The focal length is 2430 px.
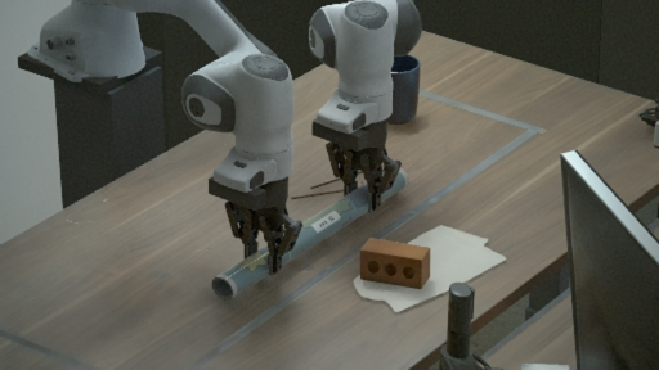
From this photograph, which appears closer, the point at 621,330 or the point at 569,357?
the point at 621,330

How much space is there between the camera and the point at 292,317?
143.81 inches

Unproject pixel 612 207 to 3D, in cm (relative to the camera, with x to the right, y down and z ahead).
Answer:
(35.5, 2.8, 304.6)

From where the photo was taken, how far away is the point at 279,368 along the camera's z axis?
11.578ft

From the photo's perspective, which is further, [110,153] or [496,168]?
[110,153]

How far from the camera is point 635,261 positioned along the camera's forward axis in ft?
9.724

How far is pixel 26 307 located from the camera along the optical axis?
3688 mm

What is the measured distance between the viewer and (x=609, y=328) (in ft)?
9.988

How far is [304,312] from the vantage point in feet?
12.027

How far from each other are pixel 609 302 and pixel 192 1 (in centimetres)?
97.4

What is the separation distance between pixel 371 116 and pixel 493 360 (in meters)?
0.442

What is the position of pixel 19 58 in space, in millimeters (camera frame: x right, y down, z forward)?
(-566, -232, 4436)

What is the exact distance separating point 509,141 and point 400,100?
20.0 centimetres

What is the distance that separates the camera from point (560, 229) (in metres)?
3.886

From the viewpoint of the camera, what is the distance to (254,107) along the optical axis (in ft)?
11.739

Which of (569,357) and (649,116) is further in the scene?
(649,116)

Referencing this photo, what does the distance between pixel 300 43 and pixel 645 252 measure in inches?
110.20
